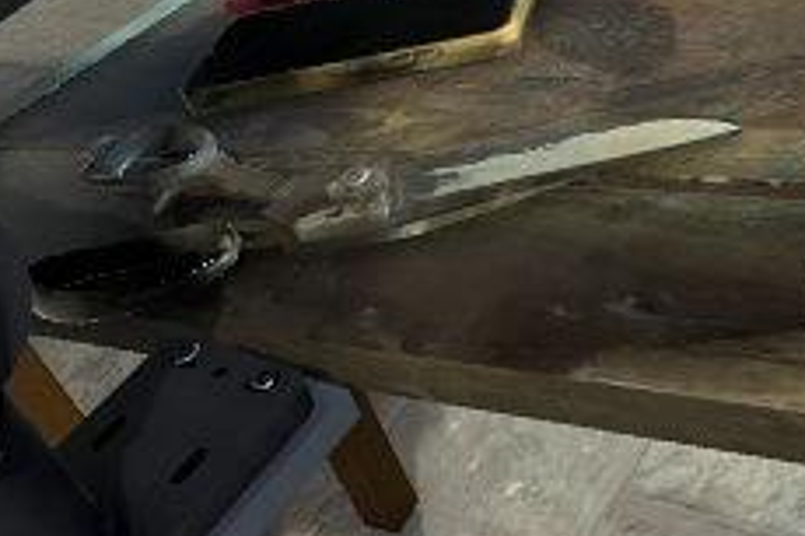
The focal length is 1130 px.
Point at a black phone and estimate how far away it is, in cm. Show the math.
Location: (477, 1)
Opposite edges: (192, 70), (535, 1)
Size in the image = √((535 - 192)² + (70 - 1)²) = 350 px
True size ≈ 17.2 cm
Distance = focal length · true size / size in the image = 1130 · 17.2 / 350 = 55.5 cm
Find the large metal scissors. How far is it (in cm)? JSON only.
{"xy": [306, 211], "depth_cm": 42.1}
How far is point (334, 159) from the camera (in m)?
0.477
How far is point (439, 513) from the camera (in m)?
1.011
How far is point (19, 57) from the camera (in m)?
0.680
